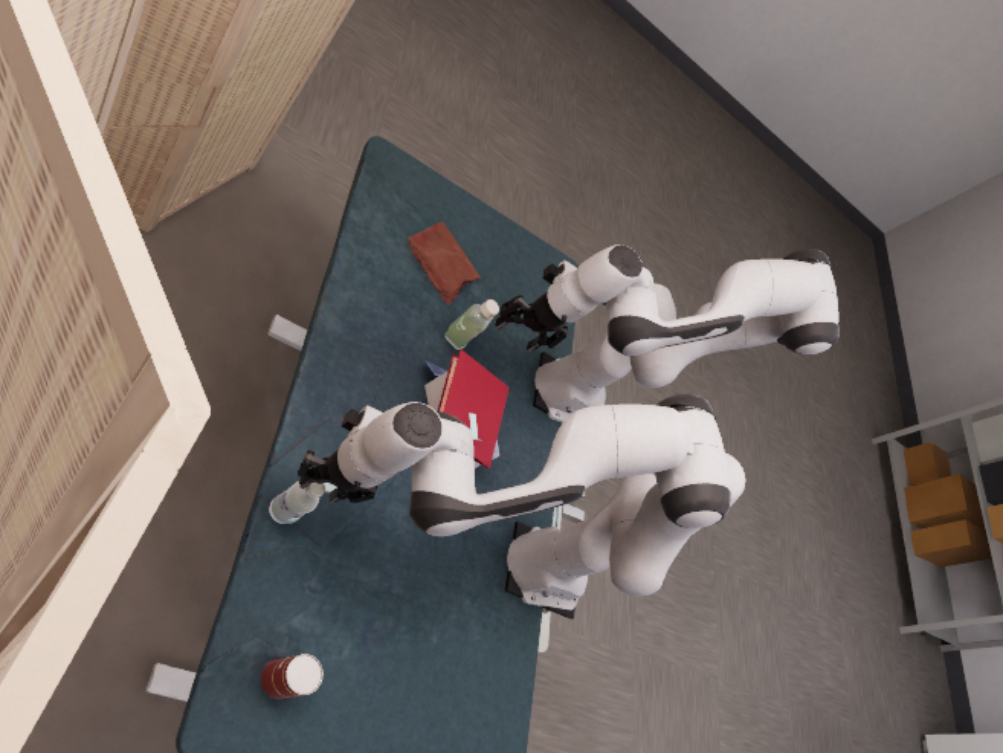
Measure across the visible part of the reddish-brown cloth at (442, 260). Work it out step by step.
True size ≈ 17.3 cm
Edges: (422, 230), (461, 288)
Size in pixels = sqrt((461 - 422)^2 + (288 - 230)^2) = 70 px
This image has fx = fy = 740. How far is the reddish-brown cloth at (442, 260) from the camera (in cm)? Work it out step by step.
Distance from the camera = focal length * true size / size in pixels = 740 * 17.3 / 70 = 182.9 cm
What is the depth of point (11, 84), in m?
0.410
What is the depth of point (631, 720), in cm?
277.0
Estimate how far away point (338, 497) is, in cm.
128.3
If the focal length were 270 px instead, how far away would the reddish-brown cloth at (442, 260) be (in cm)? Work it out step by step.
Distance from the camera = focal length * true size / size in pixels = 270 * 17.3 / 70 = 66.7 cm
